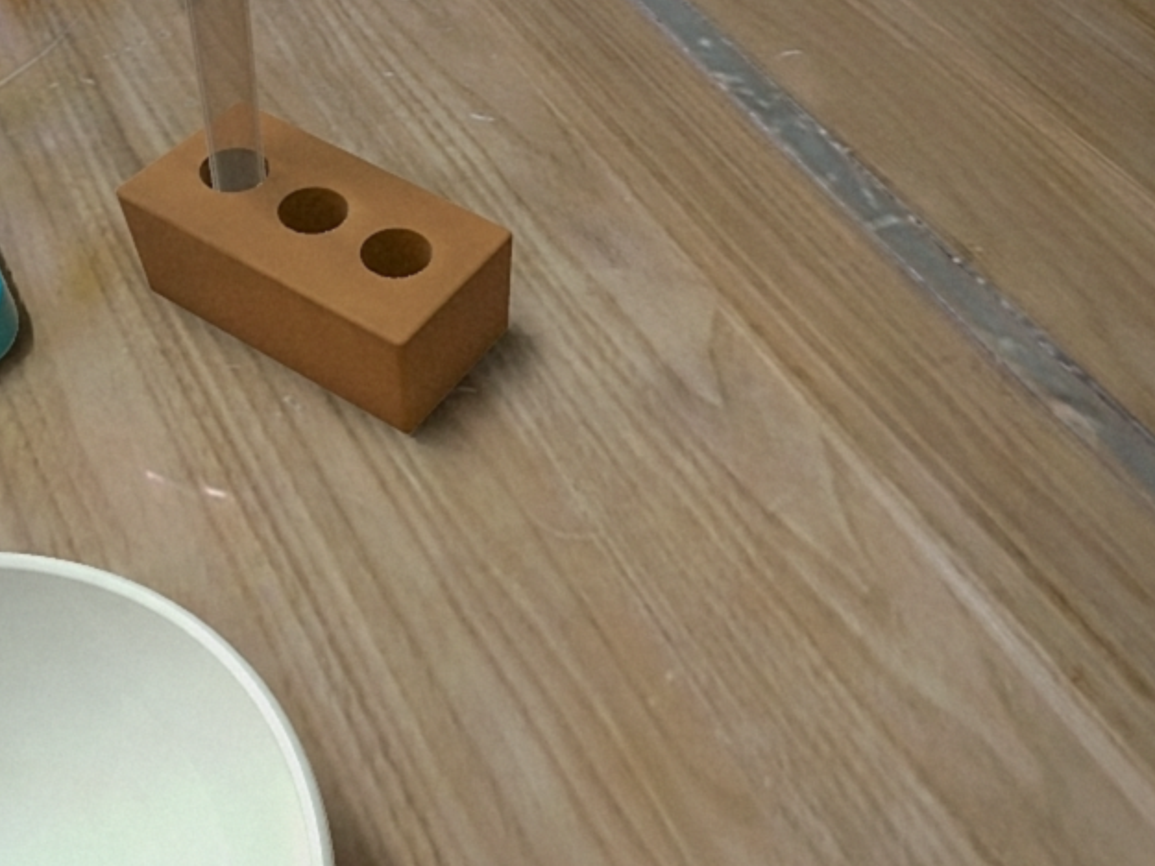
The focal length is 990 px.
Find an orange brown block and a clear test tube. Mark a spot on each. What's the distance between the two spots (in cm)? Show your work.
Orange brown block: pixel (361, 274), depth: about 26.2 cm
Clear test tube: pixel (235, 78), depth: about 25.7 cm
Offset in the image plane: about 5.9 cm
Depth offset = 26.2 - 25.7 = 0.5 cm
Straight-line distance = sqrt(offset in the image plane^2 + depth offset^2) = sqrt(5.9^2 + 0.5^2) = 5.9 cm
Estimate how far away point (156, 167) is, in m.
0.280
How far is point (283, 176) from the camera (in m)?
0.281
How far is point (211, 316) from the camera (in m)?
0.295
